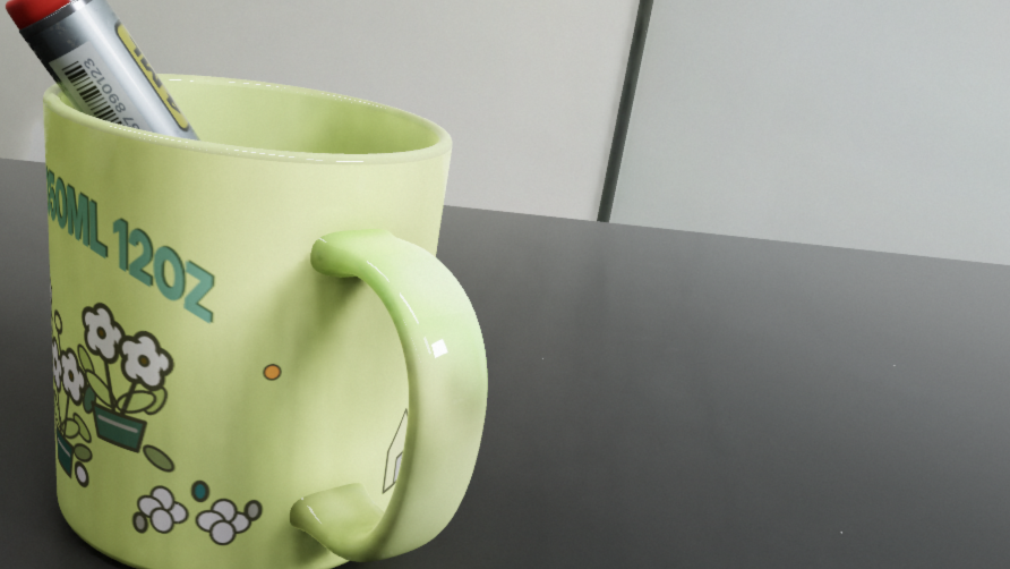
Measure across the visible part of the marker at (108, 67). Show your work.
True size ≈ 1.8 cm
Endpoints: (66, 96), (139, 47)
Size in pixels = √((139 − 66)² + (96 − 47)²) = 88 px
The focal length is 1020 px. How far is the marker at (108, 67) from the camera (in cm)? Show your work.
Depth = focal length × true size ÷ size in pixels = 1020 × 1.8 ÷ 88 = 20.9 cm
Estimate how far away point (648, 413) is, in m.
0.34
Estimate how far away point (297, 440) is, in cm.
21.1
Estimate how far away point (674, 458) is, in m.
0.32
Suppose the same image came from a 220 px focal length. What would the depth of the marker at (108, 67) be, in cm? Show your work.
Depth = focal length × true size ÷ size in pixels = 220 × 1.8 ÷ 88 = 4.5 cm
